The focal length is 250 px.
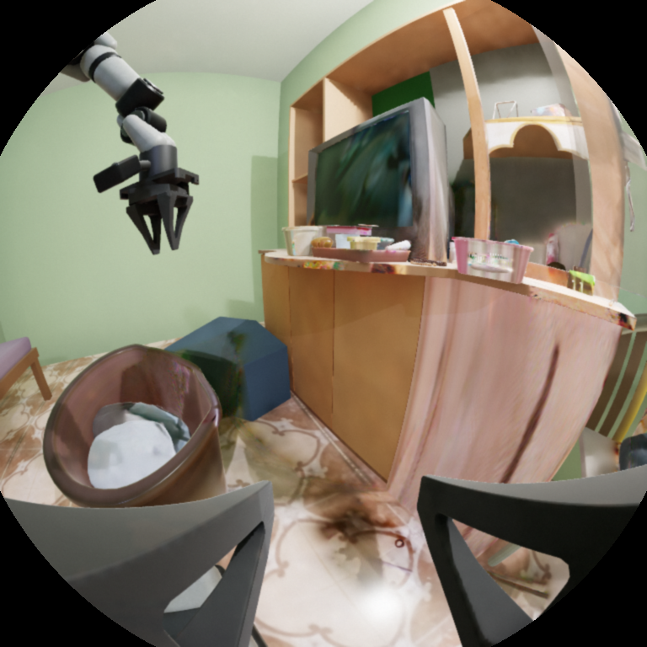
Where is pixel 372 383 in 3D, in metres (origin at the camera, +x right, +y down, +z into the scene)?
(0.155, 0.189, 0.764)

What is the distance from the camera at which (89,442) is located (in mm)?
545

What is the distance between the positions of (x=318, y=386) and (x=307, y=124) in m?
1.605

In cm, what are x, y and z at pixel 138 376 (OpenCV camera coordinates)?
(-87.0, 24.8, 94.1)

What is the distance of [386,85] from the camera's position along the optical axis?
90.3cm

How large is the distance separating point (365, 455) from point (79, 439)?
105.5cm

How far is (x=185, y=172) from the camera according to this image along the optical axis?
24.1 cm

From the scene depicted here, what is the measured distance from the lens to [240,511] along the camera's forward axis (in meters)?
0.039

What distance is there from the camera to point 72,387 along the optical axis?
1.855 ft

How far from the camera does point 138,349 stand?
3.051 ft

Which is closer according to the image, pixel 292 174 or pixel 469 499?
pixel 469 499

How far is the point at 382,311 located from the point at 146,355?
0.996 m

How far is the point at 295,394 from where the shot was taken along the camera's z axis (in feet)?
4.537

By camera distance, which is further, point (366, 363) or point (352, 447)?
point (352, 447)

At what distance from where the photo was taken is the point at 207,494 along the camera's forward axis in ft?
1.802

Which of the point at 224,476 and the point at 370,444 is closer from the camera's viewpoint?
the point at 224,476

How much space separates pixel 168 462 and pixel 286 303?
3.000 ft
